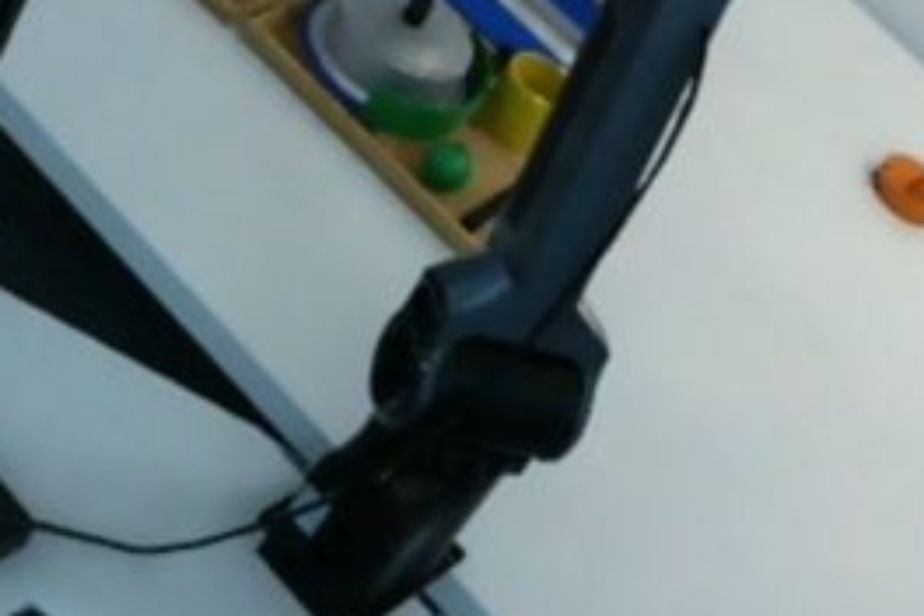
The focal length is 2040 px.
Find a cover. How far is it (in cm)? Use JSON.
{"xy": [428, 40], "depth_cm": 130.3}
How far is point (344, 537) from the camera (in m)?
1.009
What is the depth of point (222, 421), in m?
1.102
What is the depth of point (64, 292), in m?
2.138
